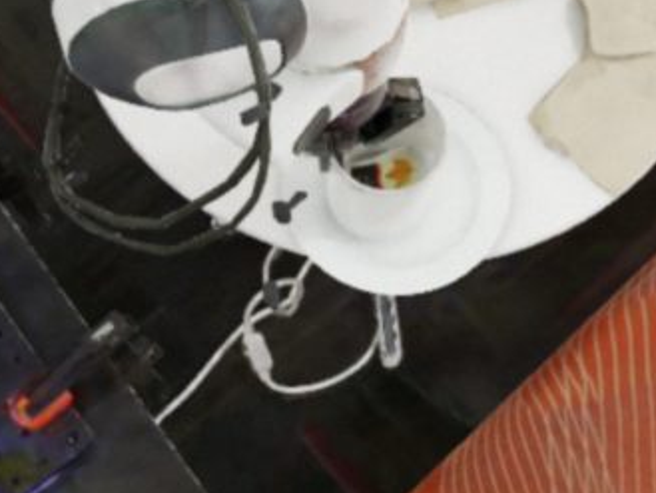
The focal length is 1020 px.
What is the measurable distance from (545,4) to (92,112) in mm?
984

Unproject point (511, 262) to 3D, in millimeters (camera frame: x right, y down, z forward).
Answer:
(295, 26, 1618)

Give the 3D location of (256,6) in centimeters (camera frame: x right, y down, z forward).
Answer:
(-3.1, -10.6, 45.0)

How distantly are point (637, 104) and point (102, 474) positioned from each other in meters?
0.539

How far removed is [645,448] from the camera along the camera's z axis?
1051mm

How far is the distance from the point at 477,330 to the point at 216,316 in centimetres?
40.9

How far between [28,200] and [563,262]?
0.923 m

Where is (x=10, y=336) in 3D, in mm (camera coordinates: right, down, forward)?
(-246, 70, 799)

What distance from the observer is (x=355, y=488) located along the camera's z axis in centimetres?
151.0

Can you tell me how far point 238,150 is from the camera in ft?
2.863

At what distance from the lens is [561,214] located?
2.800ft

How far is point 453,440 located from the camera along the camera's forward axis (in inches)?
60.28

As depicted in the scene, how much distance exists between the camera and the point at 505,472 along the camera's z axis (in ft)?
3.431

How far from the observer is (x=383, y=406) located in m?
1.548

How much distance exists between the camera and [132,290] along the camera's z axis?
1.608m

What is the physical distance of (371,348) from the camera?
5.095 feet
